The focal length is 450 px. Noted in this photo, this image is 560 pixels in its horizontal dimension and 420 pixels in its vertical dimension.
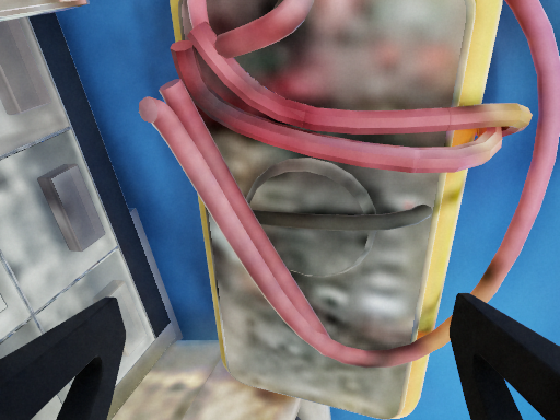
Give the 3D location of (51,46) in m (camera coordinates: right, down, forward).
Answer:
(-0.096, -0.069, 0.188)

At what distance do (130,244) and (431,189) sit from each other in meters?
0.16

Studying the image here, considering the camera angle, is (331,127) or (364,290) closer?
(331,127)

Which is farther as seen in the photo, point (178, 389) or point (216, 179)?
point (178, 389)

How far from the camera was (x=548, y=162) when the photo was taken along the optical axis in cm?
12.8

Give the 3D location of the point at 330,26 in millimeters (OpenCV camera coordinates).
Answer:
(13, -45, 110)

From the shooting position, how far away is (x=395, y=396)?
0.17 metres

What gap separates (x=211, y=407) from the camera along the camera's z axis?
0.20m

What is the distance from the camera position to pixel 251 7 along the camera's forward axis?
0.11 meters

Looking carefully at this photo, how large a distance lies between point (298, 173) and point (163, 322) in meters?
0.17

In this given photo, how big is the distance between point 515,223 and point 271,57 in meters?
0.09

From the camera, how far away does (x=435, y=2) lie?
0.331 ft

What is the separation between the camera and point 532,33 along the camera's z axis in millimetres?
117

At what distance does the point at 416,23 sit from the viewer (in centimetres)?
10.4

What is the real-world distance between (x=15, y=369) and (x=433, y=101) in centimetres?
10.6

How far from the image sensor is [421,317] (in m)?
0.15

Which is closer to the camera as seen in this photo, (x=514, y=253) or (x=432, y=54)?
(x=432, y=54)

